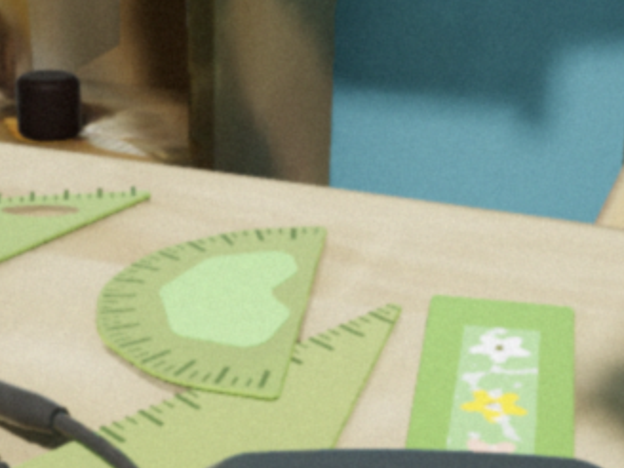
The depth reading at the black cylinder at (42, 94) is 154.8 cm.
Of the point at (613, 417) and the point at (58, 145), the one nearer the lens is the point at (613, 417).
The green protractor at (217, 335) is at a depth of 31.9 cm.
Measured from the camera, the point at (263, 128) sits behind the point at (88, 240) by 118.5 cm.
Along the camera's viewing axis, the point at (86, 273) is 36.1 cm out.
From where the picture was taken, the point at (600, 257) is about 37.1 cm away.
